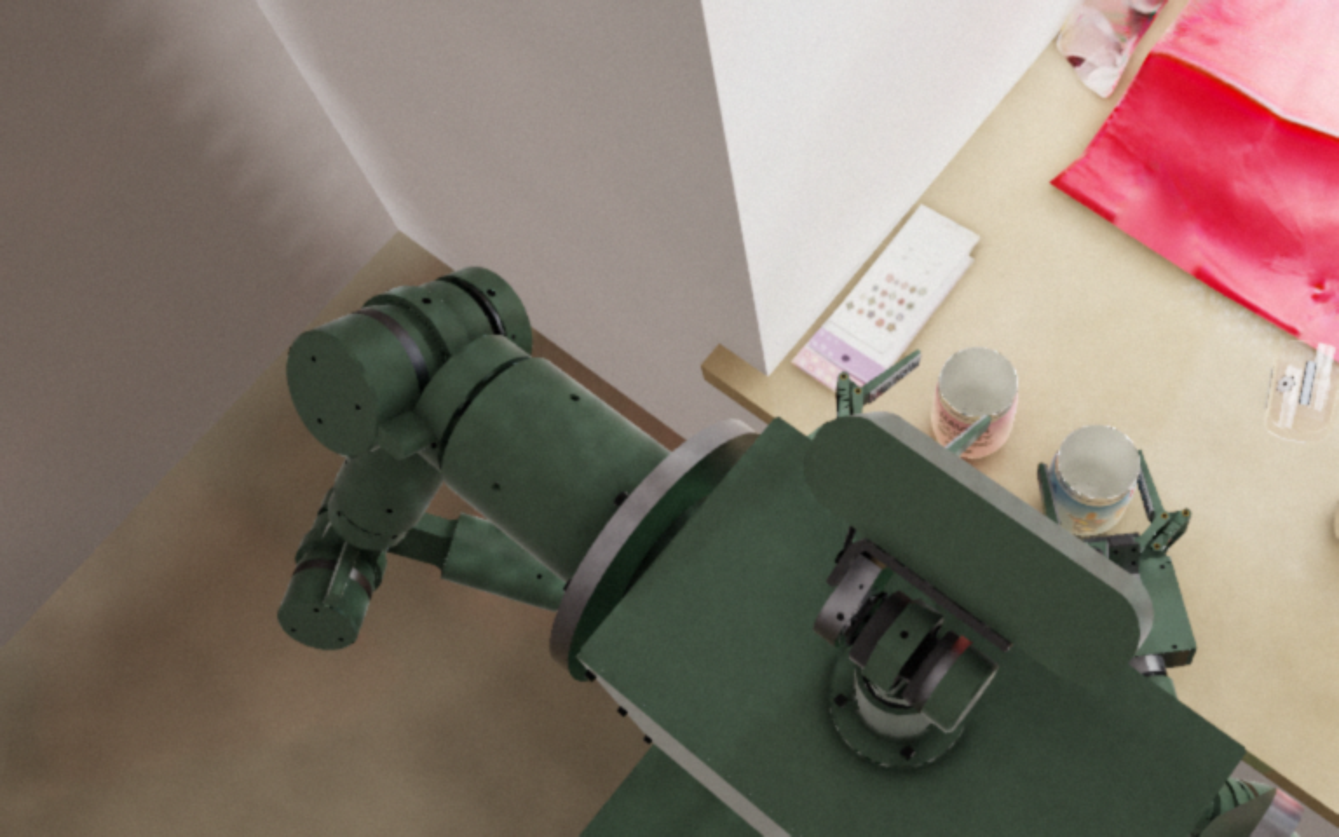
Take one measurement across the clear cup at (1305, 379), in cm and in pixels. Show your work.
Real size ≈ 10.2 cm
Endpoints: (1295, 440), (1312, 341)
Size in the image = √((1312 − 1295)² + (440 − 341)²) = 100 px
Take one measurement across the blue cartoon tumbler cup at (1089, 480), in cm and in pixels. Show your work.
Real size ≈ 8.4 cm
Endpoints: (1051, 480), (1136, 480)
Size in the image = 1136 − 1051 = 85 px
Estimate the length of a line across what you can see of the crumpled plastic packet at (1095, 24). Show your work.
Real size ≈ 8.2 cm
Endpoints: (1075, 12), (1134, 48)
Size in the image = √((1134 − 1075)² + (48 − 12)²) = 69 px
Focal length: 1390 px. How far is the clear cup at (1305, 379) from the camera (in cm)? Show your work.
Distance = focal length × real size ÷ size in the image = 1390 × 10.2 ÷ 100 = 141.8 cm
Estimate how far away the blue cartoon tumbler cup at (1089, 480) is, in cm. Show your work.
Distance = focal length × real size ÷ size in the image = 1390 × 8.4 ÷ 85 = 137.4 cm
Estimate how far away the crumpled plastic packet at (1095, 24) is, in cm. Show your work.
Distance = focal length × real size ÷ size in the image = 1390 × 8.2 ÷ 69 = 165.2 cm
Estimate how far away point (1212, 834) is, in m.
0.804
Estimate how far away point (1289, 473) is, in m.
1.427
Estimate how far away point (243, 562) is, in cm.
209.6
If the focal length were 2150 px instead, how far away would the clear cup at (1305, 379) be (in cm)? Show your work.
Distance = focal length × real size ÷ size in the image = 2150 × 10.2 ÷ 100 = 219.3 cm
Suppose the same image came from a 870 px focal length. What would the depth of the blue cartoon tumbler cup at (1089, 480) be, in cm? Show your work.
Distance = focal length × real size ÷ size in the image = 870 × 8.4 ÷ 85 = 86.0 cm
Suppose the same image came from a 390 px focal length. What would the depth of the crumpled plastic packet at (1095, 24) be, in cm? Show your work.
Distance = focal length × real size ÷ size in the image = 390 × 8.2 ÷ 69 = 46.3 cm
